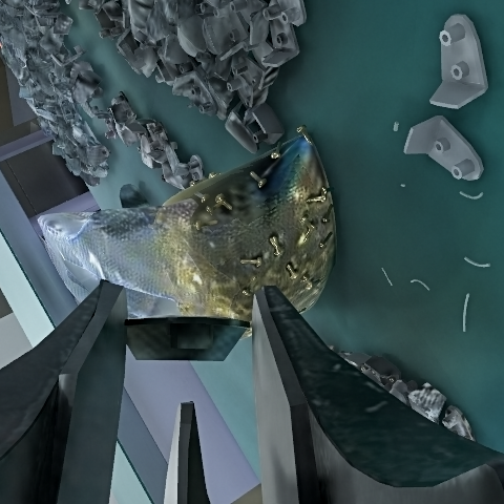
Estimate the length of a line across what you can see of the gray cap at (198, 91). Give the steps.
Actual size ≈ 2.7 cm
Edges: (175, 76), (217, 104)
Apparent size = √((217 - 175)² + (104 - 76)²) = 50 px
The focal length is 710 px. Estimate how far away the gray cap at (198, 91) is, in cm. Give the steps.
Distance from the camera = focal length · actual size / apparent size = 710 · 2.7 / 50 = 38.3 cm
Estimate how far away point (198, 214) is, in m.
0.34
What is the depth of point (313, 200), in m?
0.34
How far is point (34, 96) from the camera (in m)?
0.71
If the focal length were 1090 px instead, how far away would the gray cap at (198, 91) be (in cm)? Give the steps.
Distance from the camera = focal length · actual size / apparent size = 1090 · 2.7 / 50 = 58.9 cm
